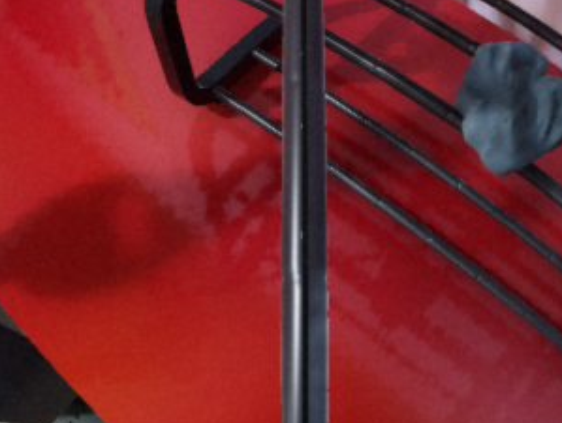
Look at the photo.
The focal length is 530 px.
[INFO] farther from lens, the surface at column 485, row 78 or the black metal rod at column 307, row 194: The surface at column 485, row 78.
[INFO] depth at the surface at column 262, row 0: 32.7 centimetres.
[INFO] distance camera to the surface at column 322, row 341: 11.9 centimetres.
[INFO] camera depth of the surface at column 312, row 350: 11.7 centimetres.
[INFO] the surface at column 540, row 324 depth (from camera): 37.4 centimetres.
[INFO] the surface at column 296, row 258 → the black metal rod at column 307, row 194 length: 1.5 centimetres.
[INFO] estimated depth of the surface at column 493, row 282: 38.9 centimetres.
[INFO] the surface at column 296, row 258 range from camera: 12.2 centimetres.
